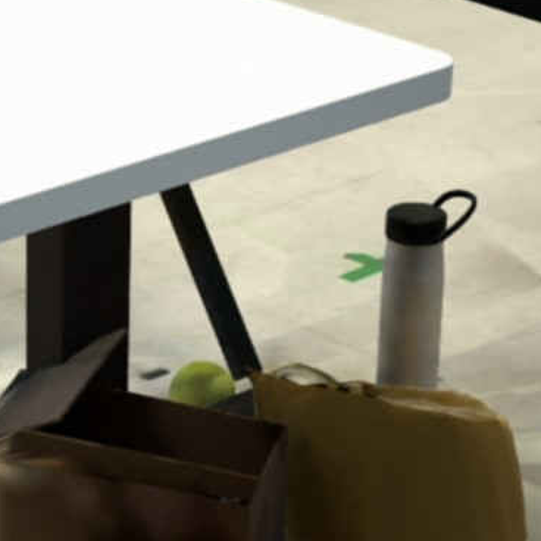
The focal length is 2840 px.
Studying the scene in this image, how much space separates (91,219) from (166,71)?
933 mm

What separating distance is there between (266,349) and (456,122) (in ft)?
2.550

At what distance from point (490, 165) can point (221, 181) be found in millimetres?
340

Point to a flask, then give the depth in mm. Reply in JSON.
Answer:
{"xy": [407, 357], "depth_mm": 2664}

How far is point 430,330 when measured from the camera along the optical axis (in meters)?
2.660

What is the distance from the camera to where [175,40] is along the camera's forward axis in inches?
61.23

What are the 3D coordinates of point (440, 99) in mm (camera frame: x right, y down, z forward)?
(91, -92, 1531)

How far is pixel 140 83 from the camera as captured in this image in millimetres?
1485

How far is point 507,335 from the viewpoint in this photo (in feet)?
9.854

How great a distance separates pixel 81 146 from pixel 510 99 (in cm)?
238.3

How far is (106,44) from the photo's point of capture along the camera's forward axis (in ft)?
5.066

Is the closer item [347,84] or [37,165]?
[37,165]

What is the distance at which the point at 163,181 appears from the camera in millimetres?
1392

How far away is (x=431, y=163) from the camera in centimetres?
349.2

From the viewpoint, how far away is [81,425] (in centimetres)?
249.8

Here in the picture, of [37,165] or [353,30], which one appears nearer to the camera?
[37,165]

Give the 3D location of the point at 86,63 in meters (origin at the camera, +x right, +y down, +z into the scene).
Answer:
(-0.098, -0.110, 1.512)
